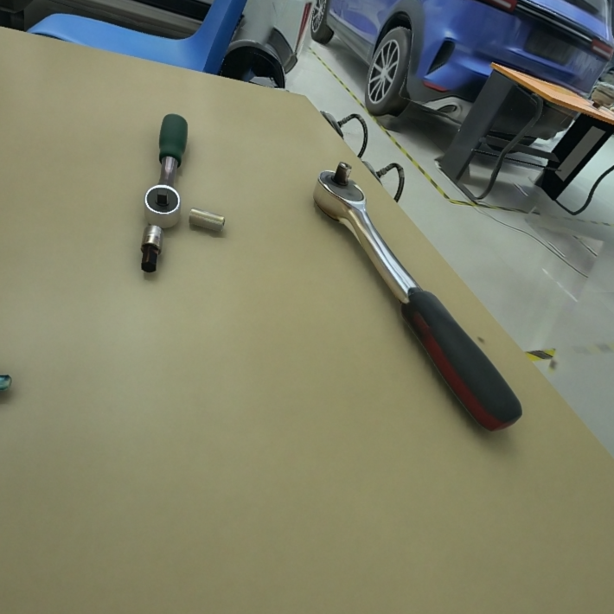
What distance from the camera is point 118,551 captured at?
13.2cm

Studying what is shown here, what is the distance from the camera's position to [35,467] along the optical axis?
0.14 metres

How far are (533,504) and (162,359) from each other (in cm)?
21.2

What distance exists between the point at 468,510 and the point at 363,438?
0.06 meters

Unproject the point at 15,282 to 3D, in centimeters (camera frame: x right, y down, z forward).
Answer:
(-15.2, -1.3, 19.3)

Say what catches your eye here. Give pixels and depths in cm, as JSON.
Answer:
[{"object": "large ratchet wrench", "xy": [489, 387], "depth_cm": 20.7}, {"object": "short socket", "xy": [217, 223], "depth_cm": 26.3}, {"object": "green handled ratchet wrench", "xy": [170, 142], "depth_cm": 30.7}, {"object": "silver bit socket", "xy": [151, 238], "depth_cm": 22.7}]

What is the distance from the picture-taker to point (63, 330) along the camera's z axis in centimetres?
18.3

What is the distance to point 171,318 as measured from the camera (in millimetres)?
206

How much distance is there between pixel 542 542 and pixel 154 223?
293mm

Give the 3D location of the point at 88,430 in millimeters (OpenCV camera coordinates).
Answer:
(-92, 52, 156)

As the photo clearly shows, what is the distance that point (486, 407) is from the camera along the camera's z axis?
20.4 cm

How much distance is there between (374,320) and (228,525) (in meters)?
0.16

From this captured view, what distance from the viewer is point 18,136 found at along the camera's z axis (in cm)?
27.8

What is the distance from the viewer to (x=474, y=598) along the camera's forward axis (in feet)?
0.51

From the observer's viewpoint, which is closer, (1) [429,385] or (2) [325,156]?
(1) [429,385]

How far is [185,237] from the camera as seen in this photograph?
10.08 inches

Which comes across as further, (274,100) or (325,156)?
(274,100)

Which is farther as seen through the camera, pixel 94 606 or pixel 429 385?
pixel 429 385
